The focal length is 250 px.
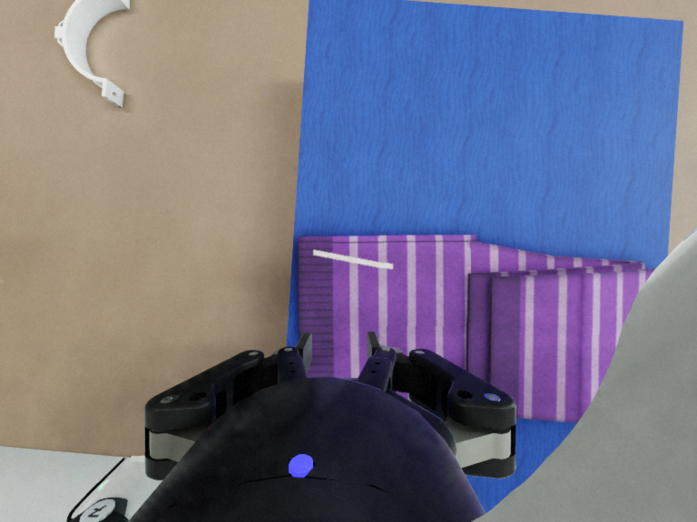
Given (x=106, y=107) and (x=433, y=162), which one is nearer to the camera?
(x=433, y=162)

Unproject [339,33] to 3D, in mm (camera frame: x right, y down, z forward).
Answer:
(-8, -216, 240)

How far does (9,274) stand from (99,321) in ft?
0.438

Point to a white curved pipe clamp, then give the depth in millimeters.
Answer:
(73,35), 320 millimeters

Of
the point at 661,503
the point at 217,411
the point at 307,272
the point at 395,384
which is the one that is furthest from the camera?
the point at 307,272

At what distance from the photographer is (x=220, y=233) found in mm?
337

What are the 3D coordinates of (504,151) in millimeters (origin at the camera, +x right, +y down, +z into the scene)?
(149, -104, 241)

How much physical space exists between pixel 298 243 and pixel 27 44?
476 mm

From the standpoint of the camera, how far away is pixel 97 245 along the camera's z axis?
1.102ft

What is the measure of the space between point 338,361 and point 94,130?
435 mm

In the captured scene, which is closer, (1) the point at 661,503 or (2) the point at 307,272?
(1) the point at 661,503

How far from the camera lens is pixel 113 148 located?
1.101 ft

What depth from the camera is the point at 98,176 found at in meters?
0.336

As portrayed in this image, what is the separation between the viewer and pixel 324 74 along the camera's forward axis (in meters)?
0.240

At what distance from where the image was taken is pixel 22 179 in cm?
33.5

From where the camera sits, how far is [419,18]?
9.46 inches

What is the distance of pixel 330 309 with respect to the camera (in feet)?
0.759

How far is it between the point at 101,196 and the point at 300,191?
0.300 meters
